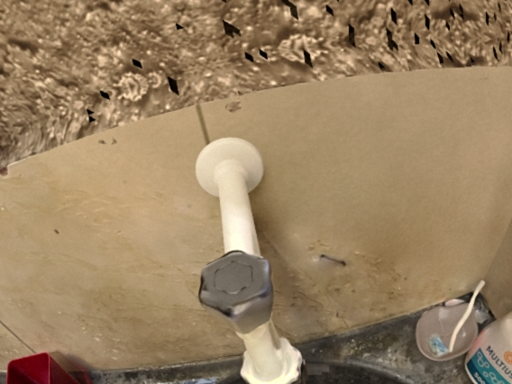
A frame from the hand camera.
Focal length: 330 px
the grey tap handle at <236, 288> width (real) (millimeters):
29
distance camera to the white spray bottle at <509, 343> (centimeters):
26.9
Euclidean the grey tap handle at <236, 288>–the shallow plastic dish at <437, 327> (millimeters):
420
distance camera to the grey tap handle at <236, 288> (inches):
4.8
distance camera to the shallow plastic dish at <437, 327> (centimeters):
40.8
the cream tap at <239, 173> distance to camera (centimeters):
23.1
